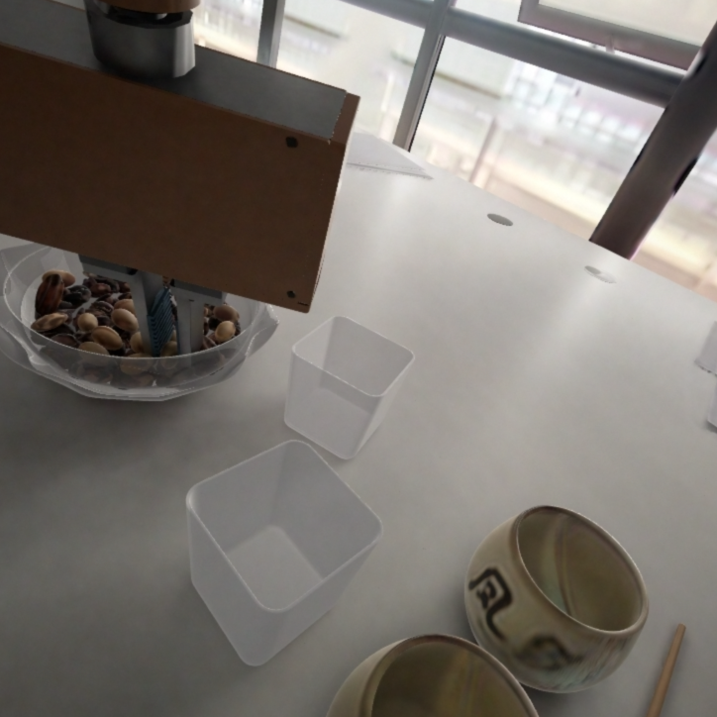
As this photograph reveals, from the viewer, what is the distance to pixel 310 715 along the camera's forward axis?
0.199m

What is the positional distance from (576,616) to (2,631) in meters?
0.273

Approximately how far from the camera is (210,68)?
18.1 centimetres

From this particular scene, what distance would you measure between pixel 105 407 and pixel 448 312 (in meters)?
0.351

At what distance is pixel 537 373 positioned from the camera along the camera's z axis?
1.549ft

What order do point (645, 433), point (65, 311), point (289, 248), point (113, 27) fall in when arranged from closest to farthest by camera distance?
1. point (113, 27)
2. point (289, 248)
3. point (65, 311)
4. point (645, 433)

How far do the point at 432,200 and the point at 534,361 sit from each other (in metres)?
0.460

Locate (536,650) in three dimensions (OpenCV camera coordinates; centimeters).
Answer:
(7.6, 12.5, 20.5)

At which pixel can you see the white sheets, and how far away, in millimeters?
(387,156), 999 millimeters

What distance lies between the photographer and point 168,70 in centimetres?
16.8

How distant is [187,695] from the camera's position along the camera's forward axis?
193 millimetres

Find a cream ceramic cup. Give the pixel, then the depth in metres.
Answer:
(534,615), 0.204 metres

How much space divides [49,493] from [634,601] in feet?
0.961

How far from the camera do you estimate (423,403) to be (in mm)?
388

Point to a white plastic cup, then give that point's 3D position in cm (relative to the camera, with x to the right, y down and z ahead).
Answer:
[246,558], at (-5.8, 10.2, 24.4)

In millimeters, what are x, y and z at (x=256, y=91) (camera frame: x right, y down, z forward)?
(-37, -98, 178)

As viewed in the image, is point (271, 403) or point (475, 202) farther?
point (475, 202)

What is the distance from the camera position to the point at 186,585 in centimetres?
22.7

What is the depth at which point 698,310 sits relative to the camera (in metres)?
0.754

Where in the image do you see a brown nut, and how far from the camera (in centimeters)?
(48, 298), 30.9 centimeters

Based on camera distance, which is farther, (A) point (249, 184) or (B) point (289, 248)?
(B) point (289, 248)
